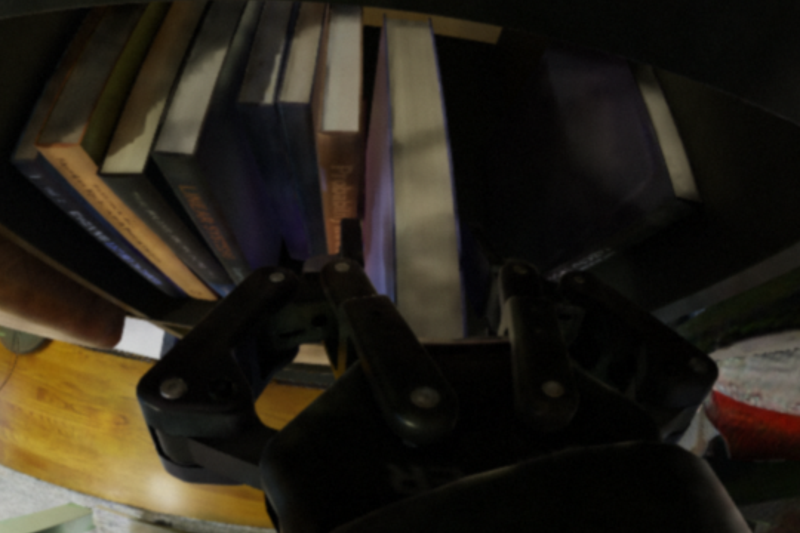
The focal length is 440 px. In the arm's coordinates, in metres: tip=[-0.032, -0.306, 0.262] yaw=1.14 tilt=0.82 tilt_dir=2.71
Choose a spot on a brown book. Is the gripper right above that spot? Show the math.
Brown book: pixel (347, 33)
Spot straight below the gripper: (364, 330)
Error right in the image ≈ -0.027 m
Error up in the image ≈ 0.094 m
Image right, in the arm's axes = (cos(yaw), sin(yaw)) = (cos(1.14), sin(1.14)) = (0.418, 0.909)
Image up, in the arm's axes = (-sin(yaw), cos(yaw)) = (-0.909, 0.418)
Move = error right × image right + error up × image up = -0.027 × (0.418, 0.909) + 0.094 × (-0.909, 0.418) = (-0.097, 0.015) m
New position = tip + move = (-0.032, -0.306) + (-0.097, 0.015) = (-0.129, -0.291) m
Distance to move = √((-0.097)² + 0.015²) = 0.098 m
Lined up (within 0.02 m)? 0.098 ≥ 0.02, so no
